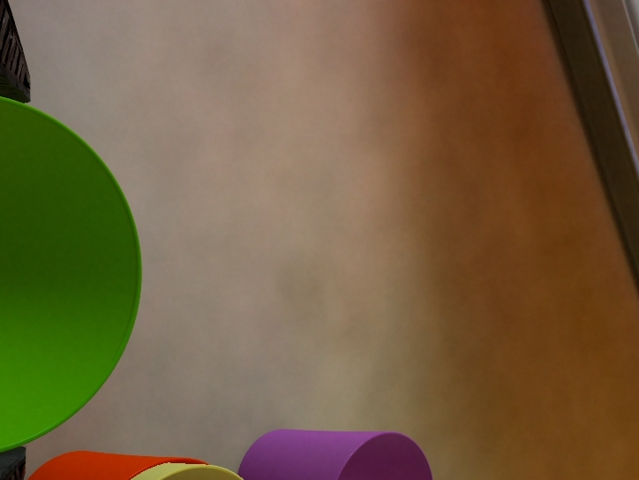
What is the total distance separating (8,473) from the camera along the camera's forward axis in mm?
170

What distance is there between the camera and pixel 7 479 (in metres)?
0.169

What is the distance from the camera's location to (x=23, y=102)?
18.9cm

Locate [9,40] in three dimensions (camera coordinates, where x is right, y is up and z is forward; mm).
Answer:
(-64, 41, 169)

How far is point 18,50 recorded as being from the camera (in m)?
0.176

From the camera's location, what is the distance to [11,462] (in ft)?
0.568

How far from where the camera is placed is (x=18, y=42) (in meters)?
0.175

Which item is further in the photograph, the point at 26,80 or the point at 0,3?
the point at 26,80

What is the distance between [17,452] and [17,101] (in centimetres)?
8.0

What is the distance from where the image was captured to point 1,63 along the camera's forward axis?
0.538ft

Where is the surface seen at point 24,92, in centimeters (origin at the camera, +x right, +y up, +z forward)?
(-6.5, 3.3, 18.0)

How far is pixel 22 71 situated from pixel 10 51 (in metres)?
0.010

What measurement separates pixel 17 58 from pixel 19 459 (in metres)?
0.087

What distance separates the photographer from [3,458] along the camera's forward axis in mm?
177

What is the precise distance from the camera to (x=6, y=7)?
0.168 m

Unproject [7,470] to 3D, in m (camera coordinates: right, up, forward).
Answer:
(-0.065, -0.048, 0.169)

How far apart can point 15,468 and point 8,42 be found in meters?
0.090

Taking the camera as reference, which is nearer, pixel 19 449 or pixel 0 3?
pixel 0 3
